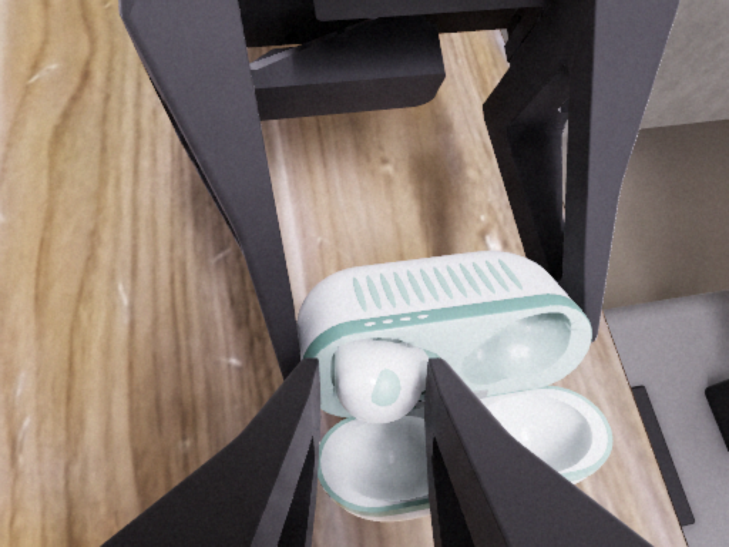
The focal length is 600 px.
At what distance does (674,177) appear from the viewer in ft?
4.379

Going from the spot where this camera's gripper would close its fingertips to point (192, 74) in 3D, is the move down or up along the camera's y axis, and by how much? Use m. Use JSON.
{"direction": "up", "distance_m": 0.056}

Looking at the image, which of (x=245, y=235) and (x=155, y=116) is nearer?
(x=245, y=235)

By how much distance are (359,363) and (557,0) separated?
0.288ft

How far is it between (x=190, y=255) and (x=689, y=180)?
4.532ft

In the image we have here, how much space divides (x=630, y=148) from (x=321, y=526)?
0.139 m

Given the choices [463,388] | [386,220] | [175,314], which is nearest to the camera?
[463,388]

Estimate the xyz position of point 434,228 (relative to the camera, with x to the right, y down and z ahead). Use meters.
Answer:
(0.027, -0.017, 0.232)

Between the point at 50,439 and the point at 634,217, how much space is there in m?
1.297

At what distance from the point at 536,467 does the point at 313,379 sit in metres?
0.042

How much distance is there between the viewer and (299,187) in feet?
0.766

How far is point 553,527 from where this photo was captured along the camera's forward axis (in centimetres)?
6.1

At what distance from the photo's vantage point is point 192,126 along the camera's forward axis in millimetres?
106

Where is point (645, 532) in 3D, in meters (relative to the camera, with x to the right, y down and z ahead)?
(0.091, 0.083, 0.194)

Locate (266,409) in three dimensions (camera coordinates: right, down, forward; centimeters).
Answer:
(-1.4, 2.0, 8.9)

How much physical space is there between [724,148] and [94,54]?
1482 millimetres

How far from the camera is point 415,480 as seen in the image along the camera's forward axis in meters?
0.126

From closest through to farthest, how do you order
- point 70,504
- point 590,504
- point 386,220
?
point 590,504 → point 70,504 → point 386,220

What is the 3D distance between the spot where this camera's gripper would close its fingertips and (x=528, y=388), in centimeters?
3.6

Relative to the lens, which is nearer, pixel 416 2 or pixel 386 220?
pixel 416 2

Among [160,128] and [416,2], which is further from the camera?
[160,128]

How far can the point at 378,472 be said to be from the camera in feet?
0.416

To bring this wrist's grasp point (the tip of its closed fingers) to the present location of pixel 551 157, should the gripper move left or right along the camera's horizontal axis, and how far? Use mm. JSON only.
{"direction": "right", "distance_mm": 48}

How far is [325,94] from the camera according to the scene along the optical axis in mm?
160

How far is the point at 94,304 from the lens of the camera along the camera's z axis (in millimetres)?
208

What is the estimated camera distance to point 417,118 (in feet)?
0.827

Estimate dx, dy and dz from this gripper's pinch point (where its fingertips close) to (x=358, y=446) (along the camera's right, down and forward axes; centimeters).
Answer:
(-0.3, 1.5, 0.8)
